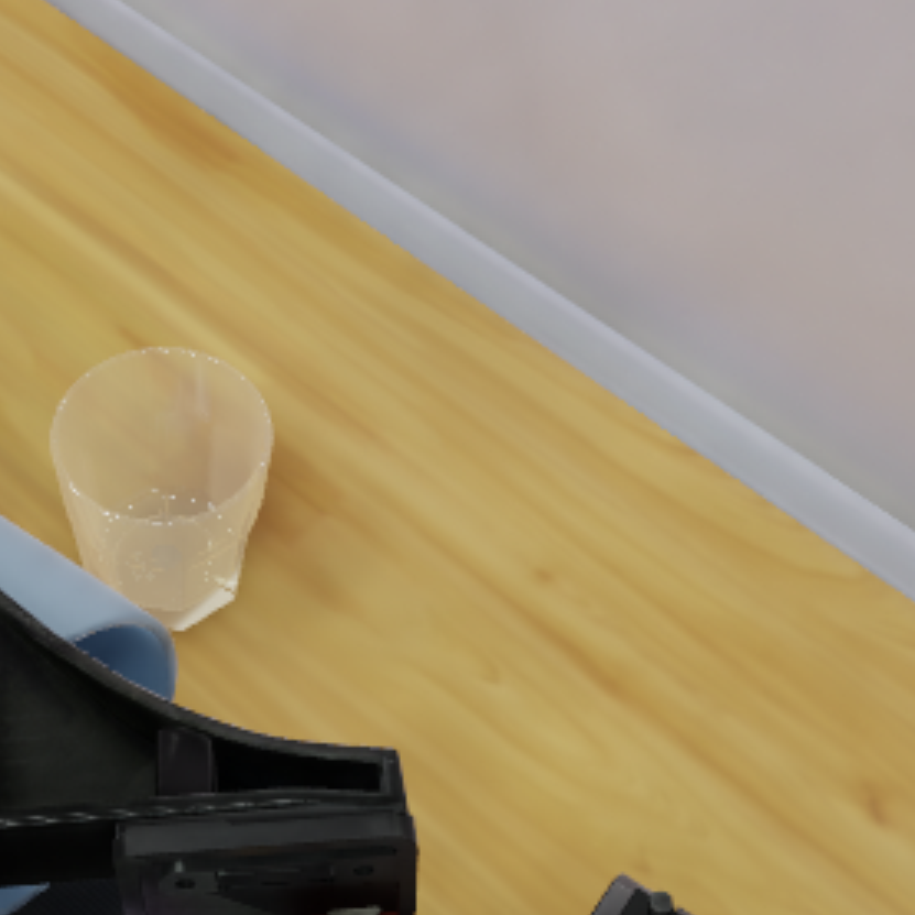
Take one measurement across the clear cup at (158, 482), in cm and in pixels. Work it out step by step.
Physical span ≈ 7.9 cm
Endpoints: (53, 454), (256, 510)
Span in pixels = √((256 - 53)² + (510 - 454)²) = 211 px
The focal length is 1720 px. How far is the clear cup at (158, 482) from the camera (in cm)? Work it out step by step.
Depth = focal length × physical span / span in pixels = 1720 × 7.9 / 211 = 64.4 cm
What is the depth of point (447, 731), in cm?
66.8
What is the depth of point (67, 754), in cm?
31.7
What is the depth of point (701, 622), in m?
0.70
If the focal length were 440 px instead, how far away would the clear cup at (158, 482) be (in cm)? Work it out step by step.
Depth = focal length × physical span / span in pixels = 440 × 7.9 / 211 = 16.5 cm
